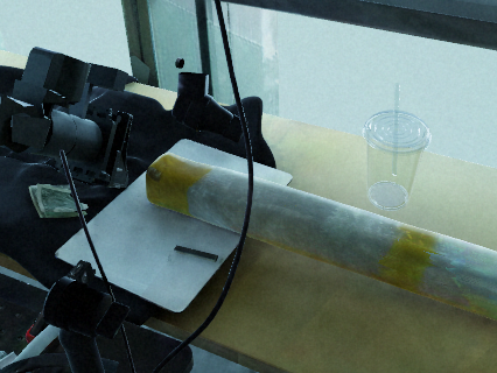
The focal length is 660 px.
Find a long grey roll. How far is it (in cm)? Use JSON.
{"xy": [334, 241], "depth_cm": 78.5}
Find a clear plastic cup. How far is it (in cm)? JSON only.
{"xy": [387, 174], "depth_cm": 87.2}
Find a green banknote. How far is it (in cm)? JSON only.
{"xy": [58, 202], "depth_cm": 92.5}
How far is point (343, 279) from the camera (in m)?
0.82
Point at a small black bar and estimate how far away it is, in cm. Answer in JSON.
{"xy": [179, 250], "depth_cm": 83.9}
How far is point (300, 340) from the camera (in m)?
0.75
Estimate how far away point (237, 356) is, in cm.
75.1
